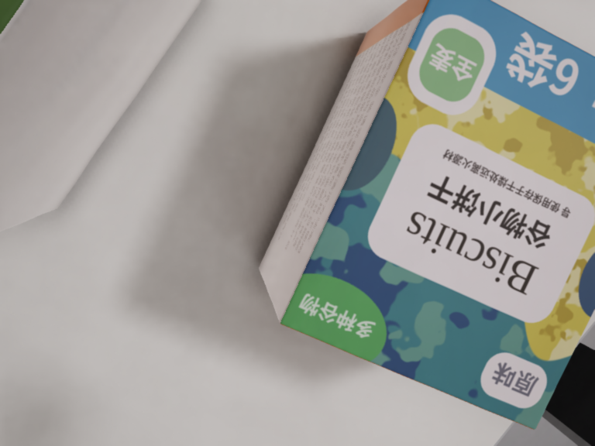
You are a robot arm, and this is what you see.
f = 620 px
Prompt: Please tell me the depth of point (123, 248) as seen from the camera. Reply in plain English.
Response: Estimated at 215mm.

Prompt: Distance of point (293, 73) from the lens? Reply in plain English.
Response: Maybe 216mm.

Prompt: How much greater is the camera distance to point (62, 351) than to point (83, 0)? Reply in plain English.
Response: It's 118mm farther away.

